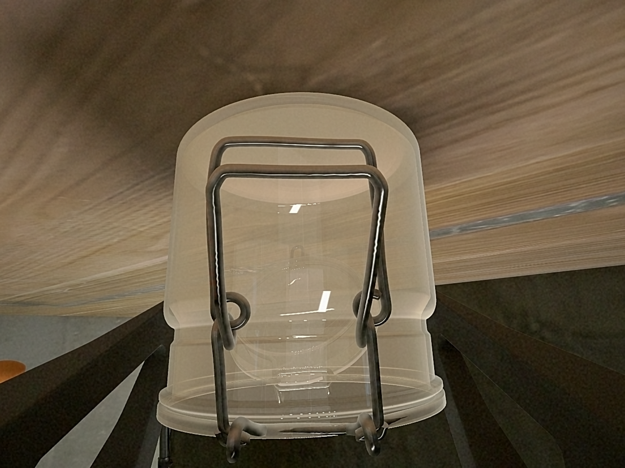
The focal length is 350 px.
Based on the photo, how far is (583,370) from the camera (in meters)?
0.061

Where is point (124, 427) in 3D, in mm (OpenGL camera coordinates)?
(-48, -50, -90)

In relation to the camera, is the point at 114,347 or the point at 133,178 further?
the point at 133,178

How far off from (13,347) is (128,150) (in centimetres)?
80.0

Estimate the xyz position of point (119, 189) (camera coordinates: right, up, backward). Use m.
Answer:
(-0.076, 0.018, -0.139)

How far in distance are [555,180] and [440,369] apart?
9.9 cm

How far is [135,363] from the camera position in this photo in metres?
0.085

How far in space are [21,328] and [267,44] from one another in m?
0.861

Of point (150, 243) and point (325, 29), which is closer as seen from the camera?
point (325, 29)

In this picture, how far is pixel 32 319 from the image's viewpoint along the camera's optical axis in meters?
0.705

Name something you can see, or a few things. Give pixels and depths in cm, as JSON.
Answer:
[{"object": "clear container", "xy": [342, 219], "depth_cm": 7.7}]

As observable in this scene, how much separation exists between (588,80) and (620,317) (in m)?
0.391

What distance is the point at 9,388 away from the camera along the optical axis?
60 mm

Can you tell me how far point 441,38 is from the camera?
2.86 inches

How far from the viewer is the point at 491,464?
0.084m

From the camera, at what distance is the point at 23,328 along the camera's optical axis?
0.690 m

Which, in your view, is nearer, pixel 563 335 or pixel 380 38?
pixel 380 38

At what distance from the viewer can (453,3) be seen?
0.213 feet
